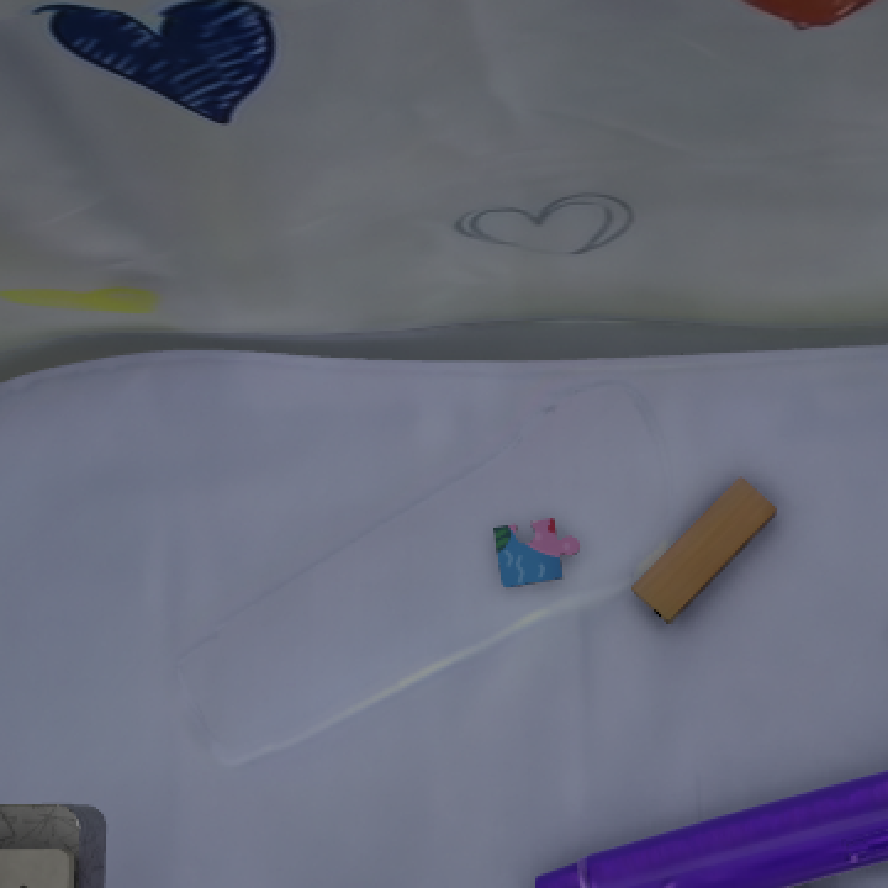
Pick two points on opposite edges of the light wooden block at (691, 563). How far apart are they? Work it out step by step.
Real size ≈ 7.6 cm
Edge pixels: (648, 607), (761, 494)
Size in the image = sqrt((761 - 648)^2 + (607 - 494)^2) = 160 px
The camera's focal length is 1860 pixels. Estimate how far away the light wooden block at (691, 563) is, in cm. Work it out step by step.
Depth = focal length * real size / size in the image = 1860 * 7.6 / 160 = 88.3 cm
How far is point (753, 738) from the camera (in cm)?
87.2
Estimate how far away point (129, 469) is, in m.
0.935
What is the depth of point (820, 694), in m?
0.873
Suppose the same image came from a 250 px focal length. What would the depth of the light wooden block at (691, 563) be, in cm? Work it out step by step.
Depth = focal length * real size / size in the image = 250 * 7.6 / 160 = 11.9 cm
